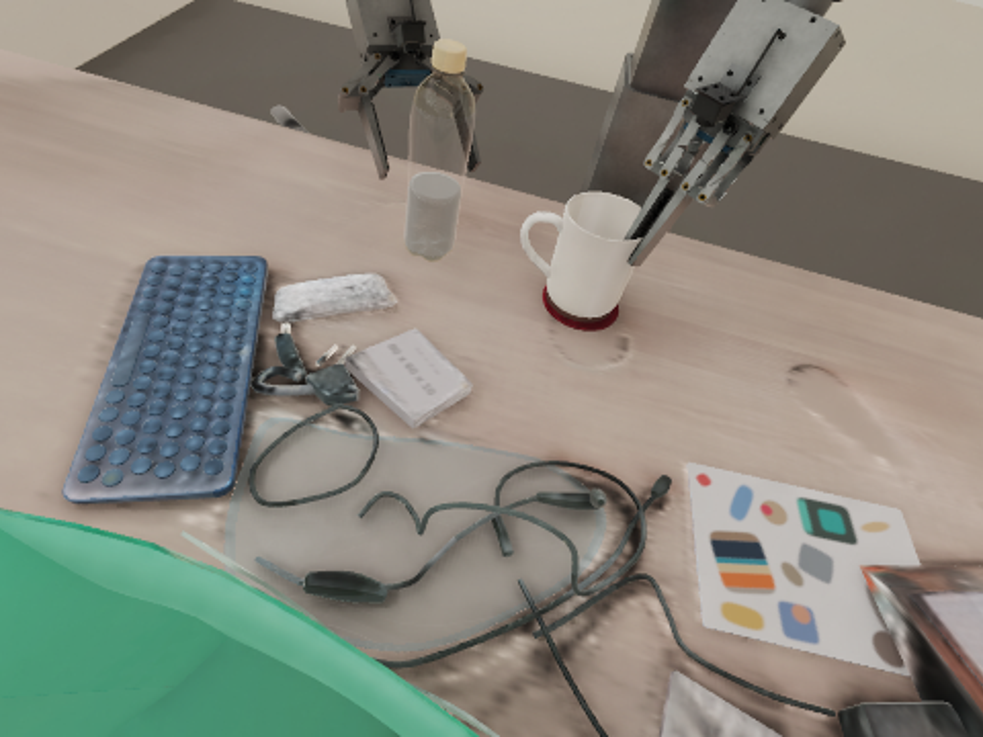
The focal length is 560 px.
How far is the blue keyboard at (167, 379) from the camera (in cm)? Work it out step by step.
Physical size ≈ 12.1 cm
Edge pixels: (106, 370), (249, 392)
Apparent size = √((249 - 106)² + (392 - 370)²) = 145 px
Distance from the camera = focal length · physical size / apparent size = 560 · 12.1 / 145 = 46.7 cm
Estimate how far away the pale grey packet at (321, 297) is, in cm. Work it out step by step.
Physical size ≈ 11.6 cm
Edge pixels: (274, 305), (389, 288)
Apparent size = √((389 - 274)² + (305 - 288)²) = 116 px
Distance from the camera = focal length · physical size / apparent size = 560 · 11.6 / 116 = 56.0 cm
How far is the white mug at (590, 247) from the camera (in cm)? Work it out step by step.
Physical size ≈ 11.6 cm
Edge pixels: (569, 200), (616, 302)
Apparent size = √((616 - 569)² + (302 - 200)²) = 112 px
Distance from the camera = focal length · physical size / apparent size = 560 · 11.6 / 112 = 58.0 cm
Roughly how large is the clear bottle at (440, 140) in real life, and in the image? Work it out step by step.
Physical size ≈ 19.6 cm
Edge pixels: (434, 261), (445, 71)
Apparent size = √((445 - 434)² + (261 - 71)²) = 190 px
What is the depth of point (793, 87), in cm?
43.4
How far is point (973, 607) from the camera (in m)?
0.44
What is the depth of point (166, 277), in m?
0.55
